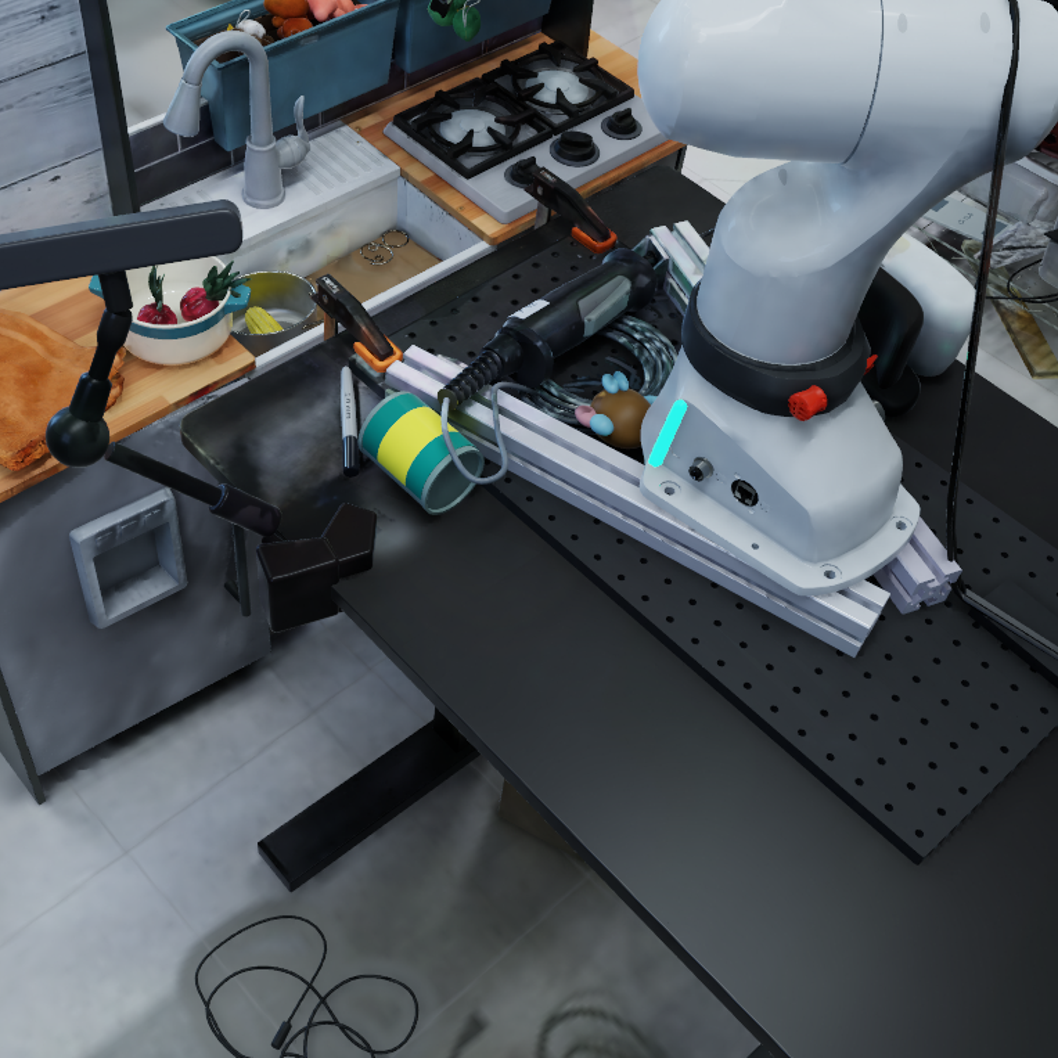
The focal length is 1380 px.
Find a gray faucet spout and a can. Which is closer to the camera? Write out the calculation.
Gray faucet spout: pixel (177, 118), depth ≈ 142.8 cm
Can: pixel (400, 442), depth ≈ 107.9 cm
Compare the depths: 107.9 < 142.8
Closer to the camera: can
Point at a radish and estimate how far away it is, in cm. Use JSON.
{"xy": [194, 309], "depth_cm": 140.6}
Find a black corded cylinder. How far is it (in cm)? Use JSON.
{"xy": [557, 327], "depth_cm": 114.8}
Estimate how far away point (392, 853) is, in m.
1.70
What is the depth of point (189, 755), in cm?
177.2
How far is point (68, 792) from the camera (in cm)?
173.1
